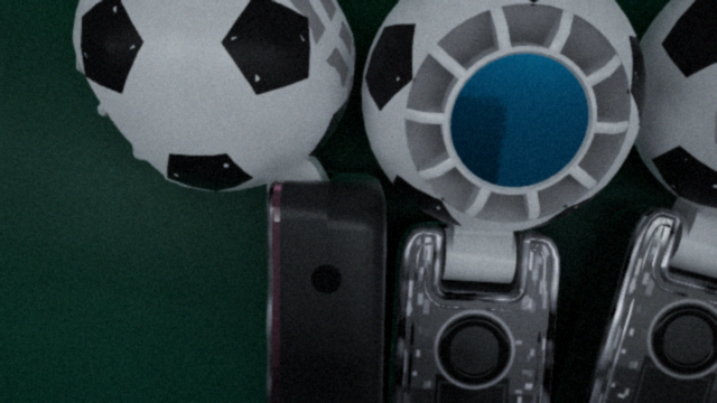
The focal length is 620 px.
Input: How far away does the spot at 473,200 sit from the point where this was shot? Write numbers in words.
Output: one hundred thirty-five millimetres
Input: Depth to the spot at 3,283, please. Write numbers in words.
Output: one hundred eighty-nine millimetres
Input: How far is the spot at 627,319 to the spot at 3,283? Write numbers in words.
Output: one hundred eighty millimetres
Input: Need to know the nearer one: the spot at 711,2 or the spot at 627,319.
Output: the spot at 711,2
Input: If I drew a straight line from the spot at 473,200 to the spot at 711,2, how long would it be? Write numbers in words.
Output: sixty-seven millimetres
